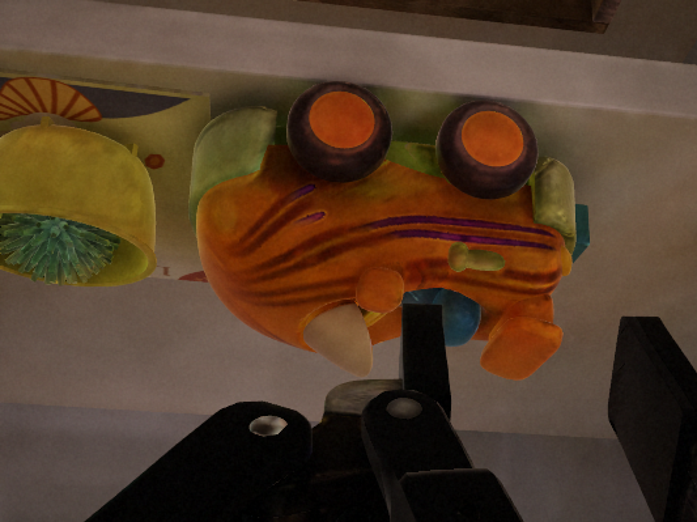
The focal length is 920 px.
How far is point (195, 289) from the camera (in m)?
0.41
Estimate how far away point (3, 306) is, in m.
0.44
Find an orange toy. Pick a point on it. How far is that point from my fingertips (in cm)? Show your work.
Where the fingertips would meet: at (524, 355), depth: about 17.5 cm
Orange toy: at (438, 232), depth: about 26.9 cm
Forward = object depth - fingertip depth = 26.9 - 17.5 = 9.4 cm
Right of the fingertips: about -1.4 cm
Down from the fingertips: about -2.6 cm
Straight-line distance = sqrt(forward^2 + right^2 + down^2) = sqrt(9.4^2 + (-1.4)^2 + (-2.6)^2) = 9.9 cm
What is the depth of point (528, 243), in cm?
27.1
